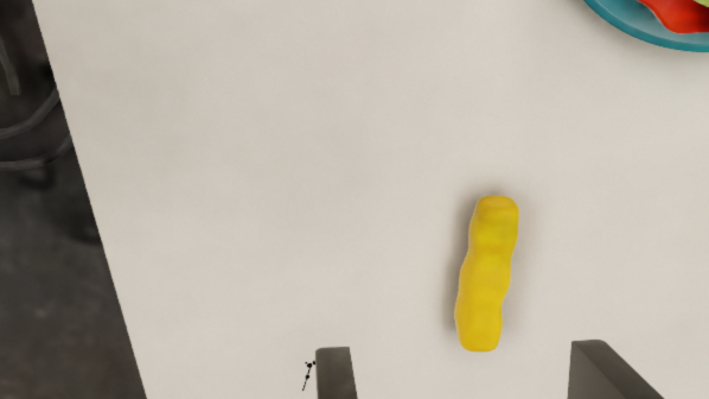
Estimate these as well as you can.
TCP approach offset of the yellow fry:
2.4 inches
vertical aim offset for the yellow fry, gripper frame:
Up: 0.8 inches
TCP to pixel (306,182) along tool axis:
2.8 inches
pixel (529,347) z distance from camera:
10.3 inches
